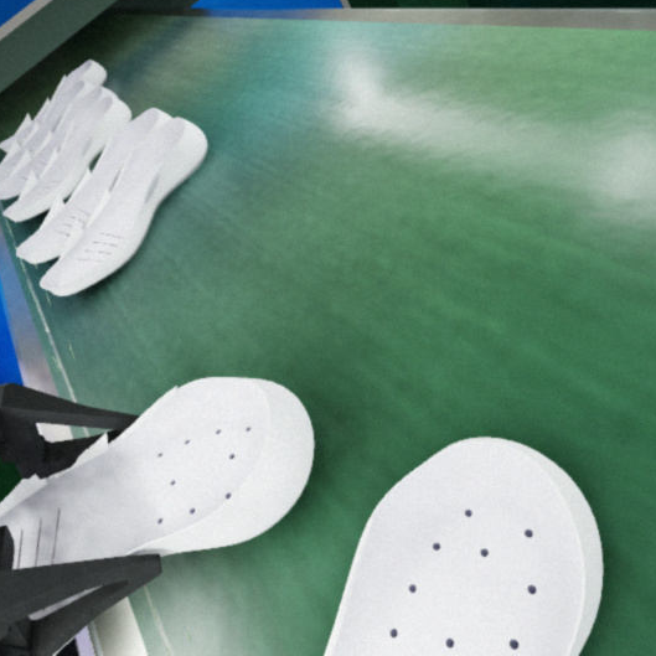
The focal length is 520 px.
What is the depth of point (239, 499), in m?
0.230
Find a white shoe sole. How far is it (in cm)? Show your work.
Pixel: (169, 158)
Edges: (59, 295), (192, 124)
Apparent span = √((192 − 59)² + (295 − 124)²) = 217 px
Real span ≈ 23.3 cm
Depth = focal length × real span / apparent span = 520 × 23.3 / 217 = 55.8 cm
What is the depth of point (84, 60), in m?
1.247
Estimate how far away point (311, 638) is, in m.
0.232
